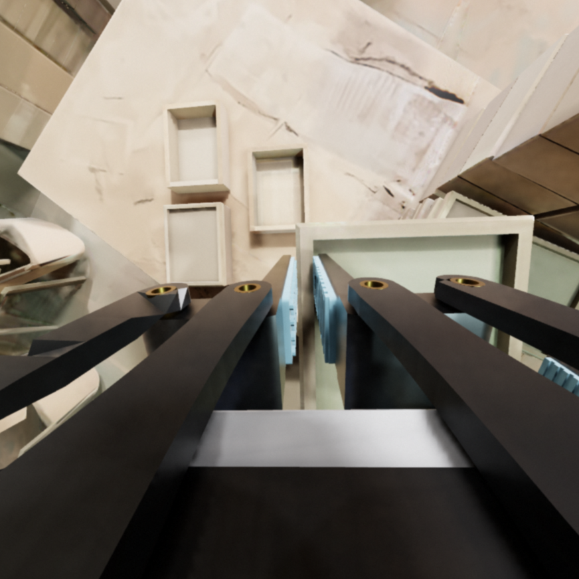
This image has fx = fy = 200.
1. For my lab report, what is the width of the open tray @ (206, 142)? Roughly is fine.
0.14m.
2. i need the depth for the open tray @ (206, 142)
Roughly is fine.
0.47m.
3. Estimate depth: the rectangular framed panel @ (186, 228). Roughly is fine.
0.44m.
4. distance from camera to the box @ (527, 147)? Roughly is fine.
0.23m.
